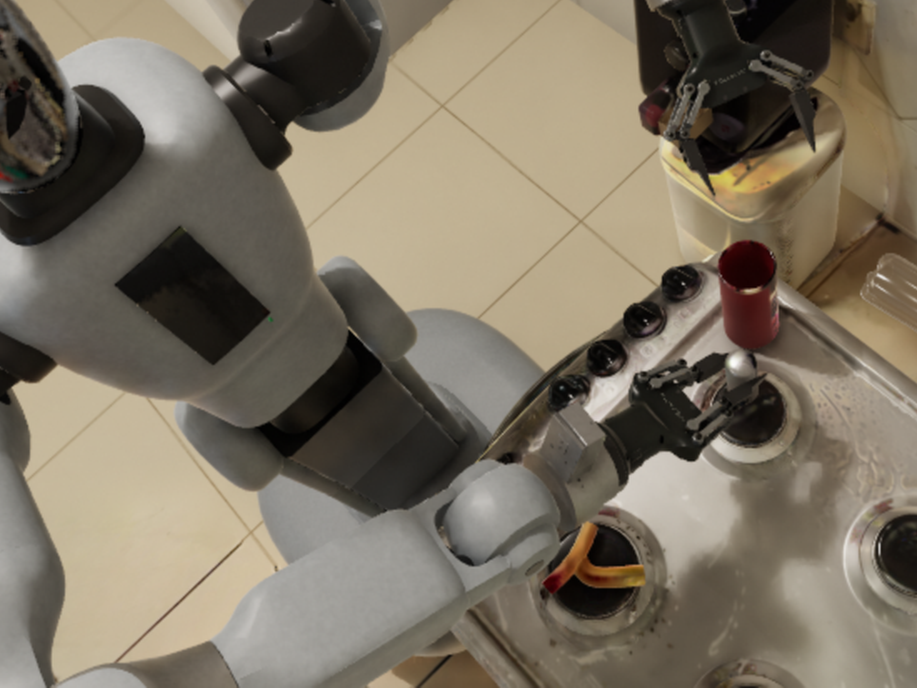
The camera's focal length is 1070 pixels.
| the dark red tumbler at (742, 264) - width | 55 millimeters |
